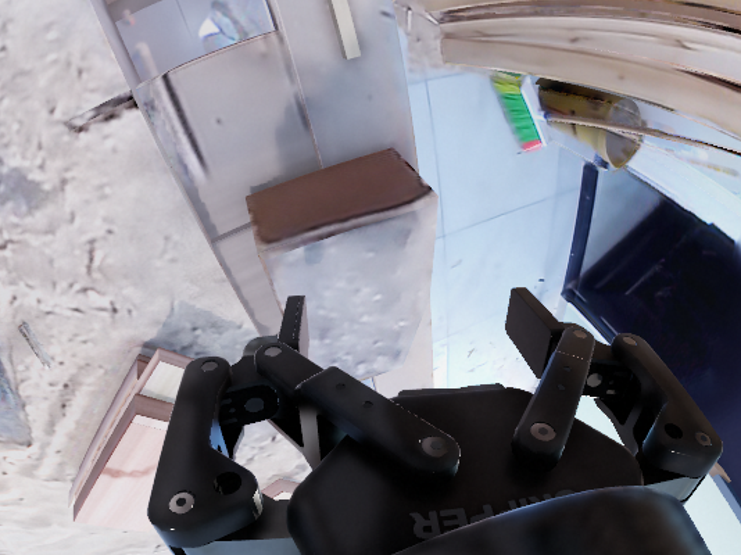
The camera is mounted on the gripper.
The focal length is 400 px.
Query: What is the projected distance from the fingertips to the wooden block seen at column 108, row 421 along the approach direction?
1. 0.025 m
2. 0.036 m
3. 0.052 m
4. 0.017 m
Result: 2
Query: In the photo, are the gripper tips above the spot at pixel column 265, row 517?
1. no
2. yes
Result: 2
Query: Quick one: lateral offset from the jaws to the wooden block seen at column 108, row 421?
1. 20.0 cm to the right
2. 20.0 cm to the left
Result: 2
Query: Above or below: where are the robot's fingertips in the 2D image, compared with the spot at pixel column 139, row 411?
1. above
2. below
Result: 1
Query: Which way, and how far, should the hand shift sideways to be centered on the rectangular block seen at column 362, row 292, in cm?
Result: 1.5 cm to the left.
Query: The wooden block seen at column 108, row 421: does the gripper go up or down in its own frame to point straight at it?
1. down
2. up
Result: 1
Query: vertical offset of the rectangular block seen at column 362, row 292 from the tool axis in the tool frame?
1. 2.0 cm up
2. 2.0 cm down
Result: 2
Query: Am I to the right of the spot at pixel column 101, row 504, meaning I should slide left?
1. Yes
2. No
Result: 1
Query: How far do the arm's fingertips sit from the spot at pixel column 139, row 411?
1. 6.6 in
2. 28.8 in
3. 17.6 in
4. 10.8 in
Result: 1
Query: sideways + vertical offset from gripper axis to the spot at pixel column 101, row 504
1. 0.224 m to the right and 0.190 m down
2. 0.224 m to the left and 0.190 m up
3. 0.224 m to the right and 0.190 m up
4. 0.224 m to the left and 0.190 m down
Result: 4
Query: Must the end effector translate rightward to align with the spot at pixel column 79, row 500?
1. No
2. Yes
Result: 1
